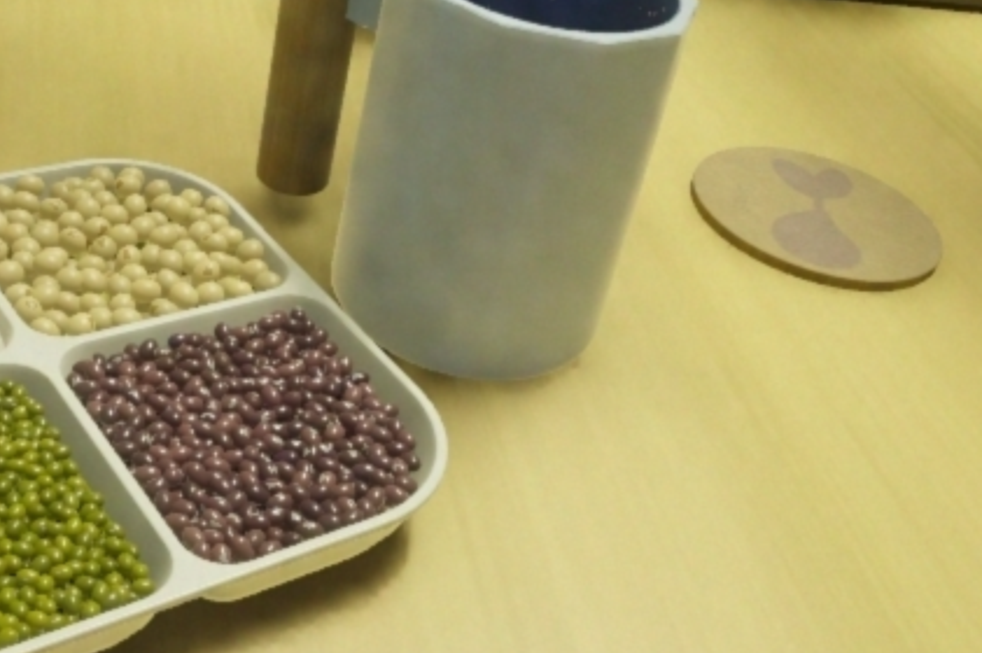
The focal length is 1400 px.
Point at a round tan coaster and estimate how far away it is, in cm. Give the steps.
Location: (763, 185)
Opposite edges: (693, 178), (939, 260)
Size in pixels = sqrt((939 - 693)**2 + (260 - 178)**2) = 259 px
Real size ~ 8.9 cm
Distance from the camera = focal length * real size / size in pixels = 1400 * 8.9 / 259 = 48.1 cm
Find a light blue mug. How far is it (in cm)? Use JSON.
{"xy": [479, 141], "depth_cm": 35.5}
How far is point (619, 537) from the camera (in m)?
0.353
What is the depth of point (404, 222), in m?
0.378
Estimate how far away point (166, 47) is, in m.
0.538
